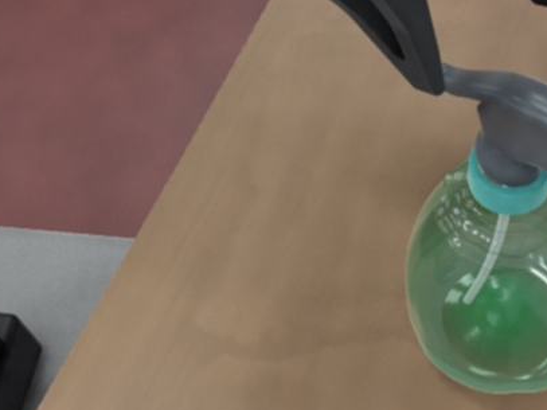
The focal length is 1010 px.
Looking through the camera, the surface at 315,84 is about 57.7 cm away.
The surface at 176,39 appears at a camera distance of 162.5 cm.
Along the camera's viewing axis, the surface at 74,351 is 51.4 cm out.
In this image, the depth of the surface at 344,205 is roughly 53.2 cm.
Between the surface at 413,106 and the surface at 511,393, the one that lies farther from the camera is the surface at 413,106.
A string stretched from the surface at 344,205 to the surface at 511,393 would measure 13.0 cm.
